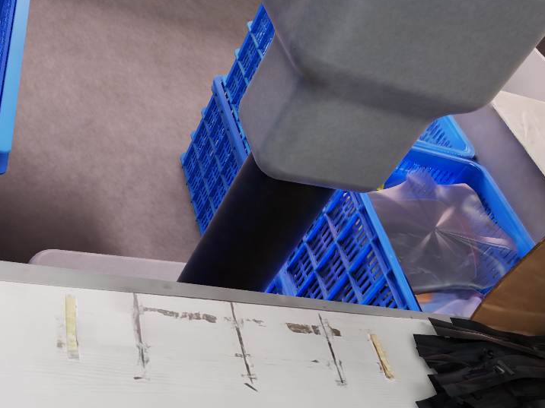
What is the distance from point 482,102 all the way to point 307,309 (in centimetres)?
31.8

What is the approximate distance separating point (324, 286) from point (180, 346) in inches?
29.95

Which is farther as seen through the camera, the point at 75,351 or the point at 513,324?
the point at 513,324

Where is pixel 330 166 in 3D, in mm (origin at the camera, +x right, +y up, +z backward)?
(71, 47, -887)

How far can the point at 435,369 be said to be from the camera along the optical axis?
0.838 m

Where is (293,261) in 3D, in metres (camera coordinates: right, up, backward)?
(0.044, -0.126, -1.536)

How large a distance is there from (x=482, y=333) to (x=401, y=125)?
0.285m

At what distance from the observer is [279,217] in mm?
961

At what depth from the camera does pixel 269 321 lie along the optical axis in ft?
2.543

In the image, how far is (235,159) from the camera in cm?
183.8

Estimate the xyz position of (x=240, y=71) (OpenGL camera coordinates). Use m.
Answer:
(-0.092, 0.372, -1.986)

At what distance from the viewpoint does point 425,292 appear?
1497 millimetres

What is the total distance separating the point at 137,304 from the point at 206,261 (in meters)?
0.347

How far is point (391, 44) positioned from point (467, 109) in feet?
0.538

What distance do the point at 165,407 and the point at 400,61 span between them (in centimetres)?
43.3

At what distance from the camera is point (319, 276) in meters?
1.443

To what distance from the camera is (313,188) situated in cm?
93.1

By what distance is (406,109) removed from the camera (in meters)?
0.844

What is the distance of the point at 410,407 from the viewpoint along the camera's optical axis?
781 millimetres
